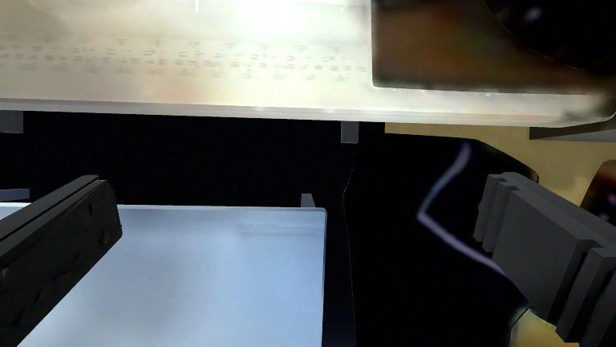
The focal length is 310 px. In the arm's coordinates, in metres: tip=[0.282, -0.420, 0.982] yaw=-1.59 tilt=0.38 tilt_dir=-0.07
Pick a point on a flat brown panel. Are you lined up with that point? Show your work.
Flat brown panel: at (418, 37)
Where the gripper would land: (301, 170)
Error right in the image ~ 0.084 m
Error up in the image ~ 0.101 m
Image right, in the arm's axes = (cos(yaw), sin(yaw)) = (cos(-1.59), sin(-1.59)) = (-0.019, -1.000)
Image up, in the arm's axes = (-sin(yaw), cos(yaw)) = (1.000, -0.019)
Move = error right * image right + error up * image up = 0.084 * (-0.019, -1.000) + 0.101 * (1.000, -0.019) = (0.099, -0.086) m
Goal = tip + move = (0.282, -0.420) + (0.099, -0.086) = (0.381, -0.506) m
Distance to move = sqrt(0.099**2 + (-0.086)**2) = 0.131 m
Lined up (within 0.02 m)? 0.131 >= 0.02, so no
